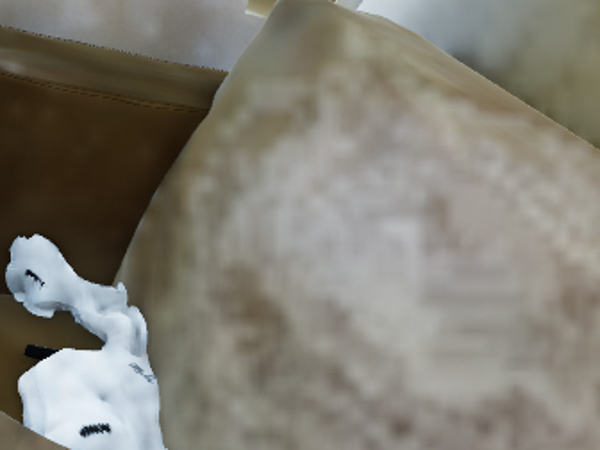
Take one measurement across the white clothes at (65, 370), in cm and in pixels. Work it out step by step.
Physical size ~ 13.0 cm
Edge pixels: (18, 380), (146, 353)
Size in the image = sqrt((146 - 18)**2 + (380 - 353)**2) = 131 px
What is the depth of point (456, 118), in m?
0.608
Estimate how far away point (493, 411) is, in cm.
44.6
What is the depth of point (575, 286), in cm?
45.1
